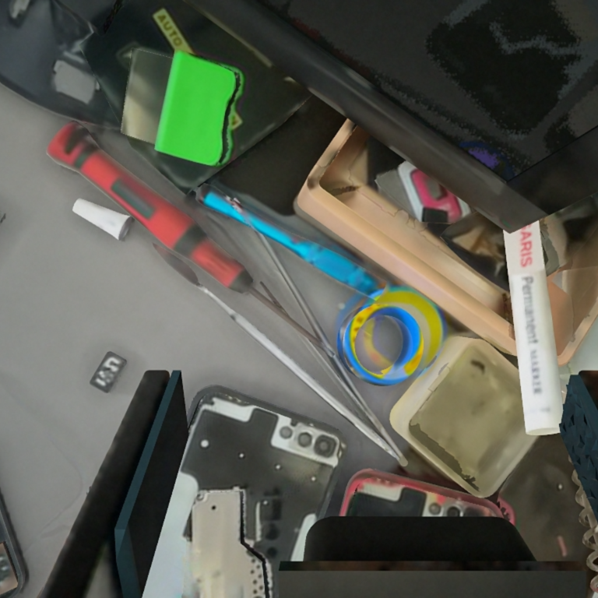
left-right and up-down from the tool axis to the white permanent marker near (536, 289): Right: 6.7 cm / down: 2.0 cm.
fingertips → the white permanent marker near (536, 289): 12.4 cm.
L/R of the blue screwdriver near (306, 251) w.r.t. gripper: Left.
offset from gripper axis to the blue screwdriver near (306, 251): Left: 2.3 cm / down: 2.1 cm.
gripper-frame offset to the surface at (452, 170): Right: 3.0 cm / up: 2.9 cm / forward: 9.5 cm.
